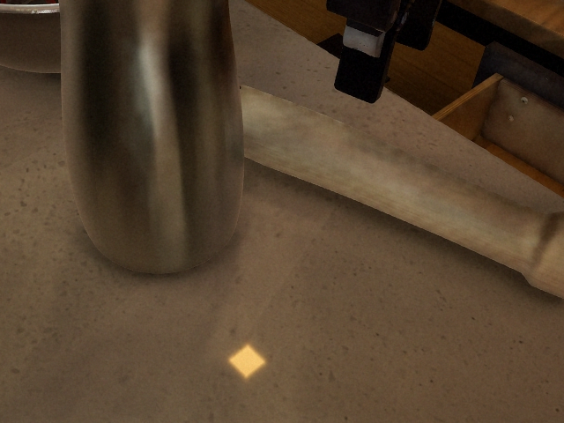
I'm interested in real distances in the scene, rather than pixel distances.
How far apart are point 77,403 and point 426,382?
157mm

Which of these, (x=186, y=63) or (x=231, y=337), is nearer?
(x=186, y=63)

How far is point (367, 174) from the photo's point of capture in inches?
14.74

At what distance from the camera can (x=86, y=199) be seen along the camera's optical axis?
0.33m

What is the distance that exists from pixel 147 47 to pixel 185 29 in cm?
1.6

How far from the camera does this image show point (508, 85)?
2.872ft

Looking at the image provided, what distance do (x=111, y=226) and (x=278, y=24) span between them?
256 mm

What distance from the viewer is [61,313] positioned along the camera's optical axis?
0.34 meters

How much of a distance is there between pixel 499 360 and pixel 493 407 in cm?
2.6

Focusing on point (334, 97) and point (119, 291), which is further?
point (334, 97)

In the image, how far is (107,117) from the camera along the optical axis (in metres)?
0.29

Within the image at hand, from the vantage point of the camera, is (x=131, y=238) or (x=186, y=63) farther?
(x=131, y=238)

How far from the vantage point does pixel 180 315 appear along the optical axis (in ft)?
1.13

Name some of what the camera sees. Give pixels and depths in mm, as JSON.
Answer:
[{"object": "wooden rolling pin", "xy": [499, 221], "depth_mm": 357}, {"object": "tall metallic container", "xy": [183, 135], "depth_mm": 296}]

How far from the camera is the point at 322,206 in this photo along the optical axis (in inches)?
15.78

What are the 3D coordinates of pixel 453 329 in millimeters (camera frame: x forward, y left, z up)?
(351, -84, -58)

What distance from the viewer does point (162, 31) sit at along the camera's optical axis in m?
0.26

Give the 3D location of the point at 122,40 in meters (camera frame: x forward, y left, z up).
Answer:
(0.263, 0.059, 0.064)
